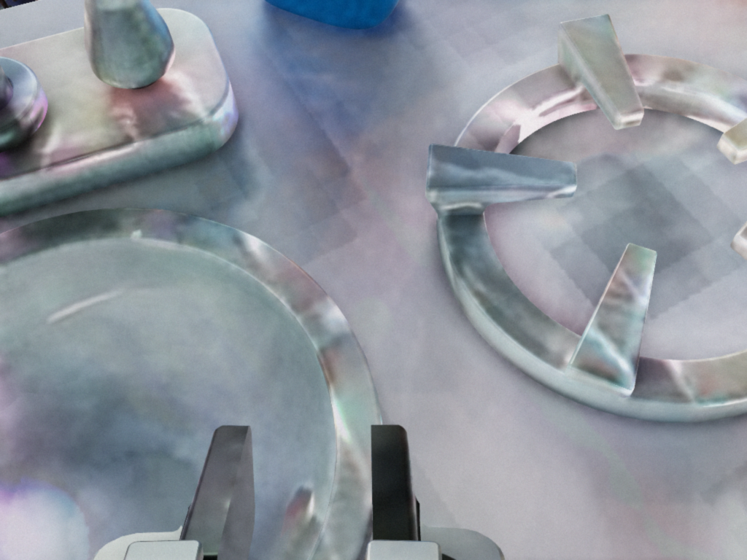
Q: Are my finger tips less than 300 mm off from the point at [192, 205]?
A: yes
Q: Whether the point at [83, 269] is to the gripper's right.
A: no
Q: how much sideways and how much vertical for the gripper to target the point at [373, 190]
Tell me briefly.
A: Just 11 mm right and 10 mm up.
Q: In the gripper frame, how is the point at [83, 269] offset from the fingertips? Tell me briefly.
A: Go 85 mm left, 14 mm down and 136 mm forward.
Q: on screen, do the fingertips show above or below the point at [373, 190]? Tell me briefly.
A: In the picture, the fingertips are below the point at [373, 190].
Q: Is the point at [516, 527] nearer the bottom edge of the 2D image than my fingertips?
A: Yes.
